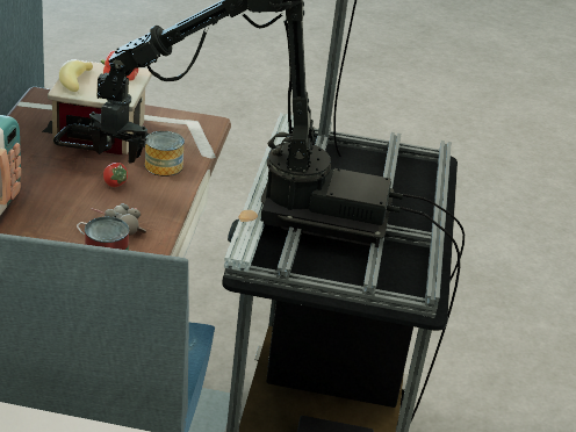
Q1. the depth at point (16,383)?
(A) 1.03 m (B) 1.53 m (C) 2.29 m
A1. B

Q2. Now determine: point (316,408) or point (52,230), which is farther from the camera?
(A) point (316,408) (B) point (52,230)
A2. A

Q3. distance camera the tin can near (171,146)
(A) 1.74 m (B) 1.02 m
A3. A

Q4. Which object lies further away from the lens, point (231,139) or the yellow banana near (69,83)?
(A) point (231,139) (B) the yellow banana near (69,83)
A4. A

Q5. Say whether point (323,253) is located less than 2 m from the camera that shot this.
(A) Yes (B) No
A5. A

